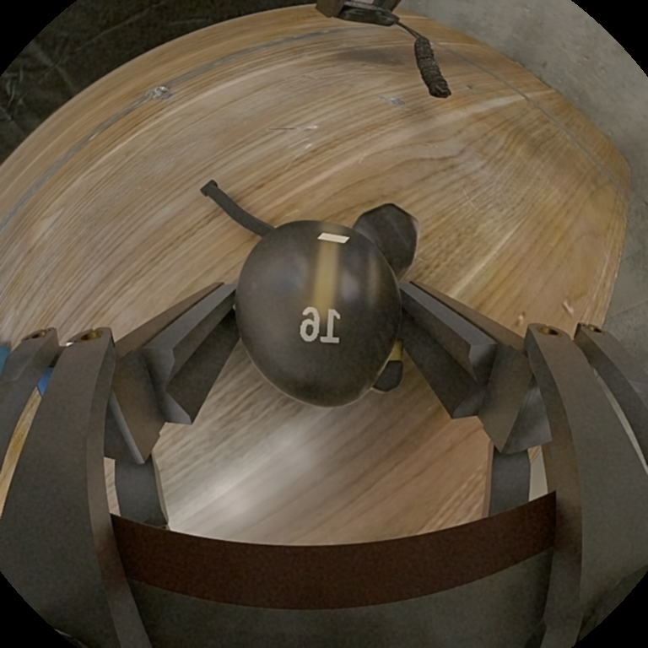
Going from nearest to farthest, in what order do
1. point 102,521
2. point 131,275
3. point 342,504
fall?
point 102,521 < point 342,504 < point 131,275

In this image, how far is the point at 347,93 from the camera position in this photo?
19.4 centimetres

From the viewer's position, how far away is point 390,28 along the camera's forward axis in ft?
0.919

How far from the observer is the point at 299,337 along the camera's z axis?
86 millimetres

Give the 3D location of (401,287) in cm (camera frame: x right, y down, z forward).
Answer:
(2.9, -1.4, 10.2)

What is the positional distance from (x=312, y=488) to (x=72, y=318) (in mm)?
176

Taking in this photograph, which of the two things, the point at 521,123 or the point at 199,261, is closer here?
the point at 199,261

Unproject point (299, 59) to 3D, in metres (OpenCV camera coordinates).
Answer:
(-0.028, -0.299, 0.217)

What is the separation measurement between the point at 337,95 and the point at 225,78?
0.423 ft

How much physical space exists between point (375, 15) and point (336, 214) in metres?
0.223

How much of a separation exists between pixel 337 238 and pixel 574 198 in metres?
0.273

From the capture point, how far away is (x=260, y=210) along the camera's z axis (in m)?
0.152

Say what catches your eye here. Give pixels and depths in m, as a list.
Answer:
- black stopwatch [354, 11]: 0.137 m
- black braided strap [430, 67]: 0.123 m
- black tape measure [322, 284]: 0.091 m

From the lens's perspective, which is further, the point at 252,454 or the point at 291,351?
the point at 252,454

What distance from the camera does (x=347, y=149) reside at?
0.556 feet

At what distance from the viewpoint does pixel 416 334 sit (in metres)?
0.091

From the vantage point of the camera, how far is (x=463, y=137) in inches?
7.27

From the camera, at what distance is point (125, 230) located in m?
0.147
